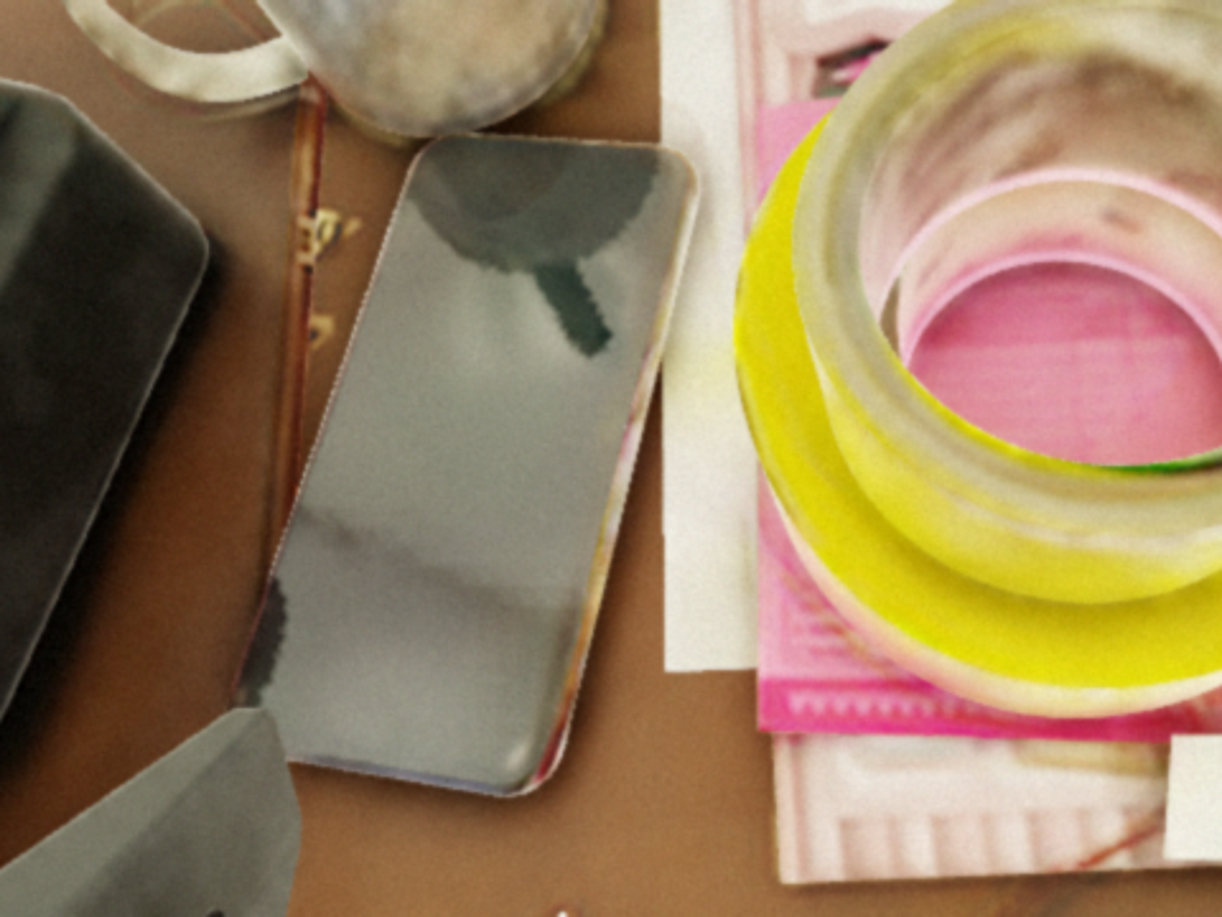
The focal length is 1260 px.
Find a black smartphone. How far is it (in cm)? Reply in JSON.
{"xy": [398, 526], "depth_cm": 28.7}
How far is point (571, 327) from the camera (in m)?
0.297
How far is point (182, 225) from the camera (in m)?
0.311
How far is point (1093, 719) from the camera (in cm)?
25.6
